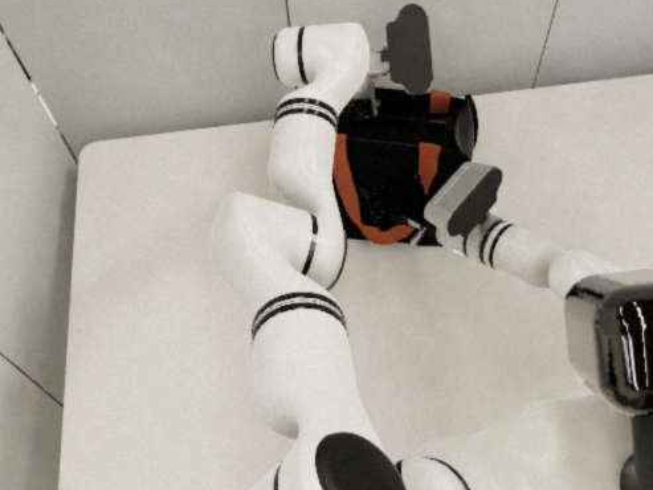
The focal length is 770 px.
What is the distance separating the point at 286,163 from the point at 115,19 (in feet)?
1.763

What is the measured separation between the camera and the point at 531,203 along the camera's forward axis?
1.167 metres

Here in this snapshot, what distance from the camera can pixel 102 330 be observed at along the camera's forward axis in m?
1.103

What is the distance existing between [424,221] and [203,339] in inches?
14.28

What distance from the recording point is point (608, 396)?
1.443ft

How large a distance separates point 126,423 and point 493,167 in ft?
1.930

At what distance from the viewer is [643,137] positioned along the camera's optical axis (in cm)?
121.4

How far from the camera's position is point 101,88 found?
1182 mm

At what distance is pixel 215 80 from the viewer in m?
1.200

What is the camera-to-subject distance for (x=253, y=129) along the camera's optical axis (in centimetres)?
125.8

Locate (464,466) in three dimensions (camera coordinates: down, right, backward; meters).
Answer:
(0.145, 0.091, -0.512)

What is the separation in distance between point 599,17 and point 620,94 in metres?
0.134

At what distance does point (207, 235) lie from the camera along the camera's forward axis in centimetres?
116.9

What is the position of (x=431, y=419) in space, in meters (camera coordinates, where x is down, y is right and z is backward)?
(0.228, 0.138, -1.022)

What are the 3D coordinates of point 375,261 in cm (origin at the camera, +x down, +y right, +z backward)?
(2.3, 7.2, -113.4)

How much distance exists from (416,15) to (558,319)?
19.12 inches

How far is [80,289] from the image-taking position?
3.726ft
